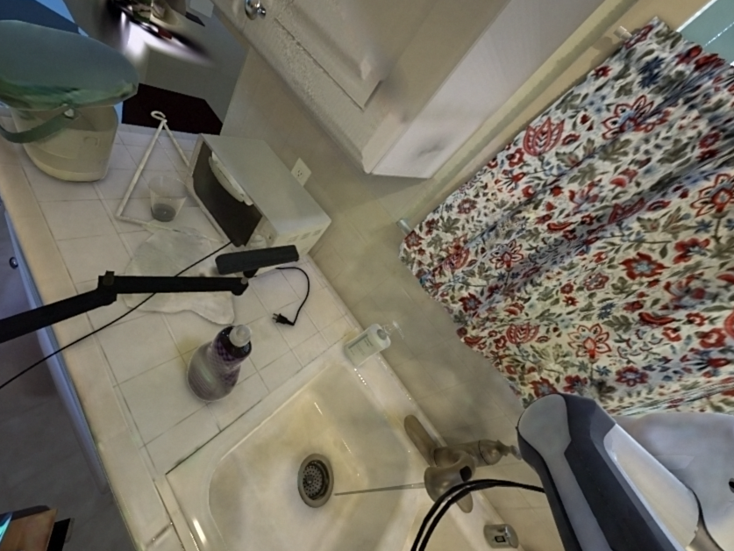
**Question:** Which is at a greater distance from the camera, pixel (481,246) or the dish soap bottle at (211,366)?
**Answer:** pixel (481,246)

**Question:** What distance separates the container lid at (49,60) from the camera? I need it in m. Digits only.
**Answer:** 0.41

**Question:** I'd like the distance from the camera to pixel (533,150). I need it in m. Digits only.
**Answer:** 0.50

